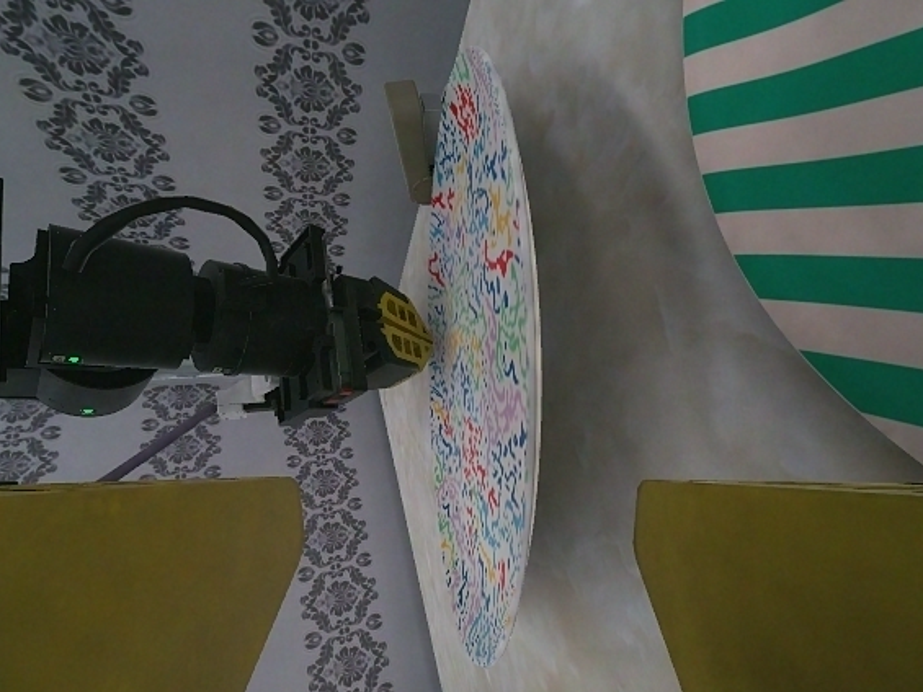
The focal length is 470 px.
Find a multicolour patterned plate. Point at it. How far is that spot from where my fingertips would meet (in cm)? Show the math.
Where the fingertips would meet: at (467, 513), depth ≈ 8.3 cm
Multicolour patterned plate: at (477, 438), depth ≈ 21.0 cm
Ahead = object depth - fingertip depth = 21.0 - 8.3 = 12.7 cm
Right of the fingertips ≈ -0.1 cm
Down from the fingertips ≈ -0.1 cm
Total distance = √(ahead² + right² + down²) = √(12.7² + (-0.1)² + (-0.1)²) = 12.7 cm
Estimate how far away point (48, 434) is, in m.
0.445
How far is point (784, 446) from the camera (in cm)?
11.4
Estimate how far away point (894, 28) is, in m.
0.085
